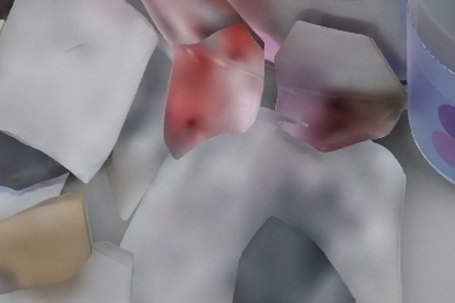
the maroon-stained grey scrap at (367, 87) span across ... 0.04 metres
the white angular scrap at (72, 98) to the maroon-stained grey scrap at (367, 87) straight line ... 0.10 metres
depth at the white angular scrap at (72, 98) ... 0.27 metres
